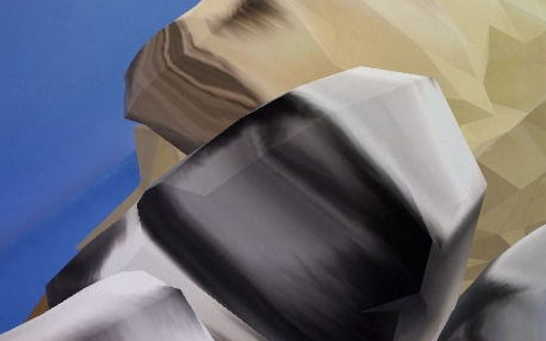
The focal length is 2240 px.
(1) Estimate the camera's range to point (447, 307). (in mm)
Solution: 464
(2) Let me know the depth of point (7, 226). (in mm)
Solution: 601
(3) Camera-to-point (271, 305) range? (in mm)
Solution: 433
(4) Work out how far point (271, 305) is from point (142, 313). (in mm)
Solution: 25
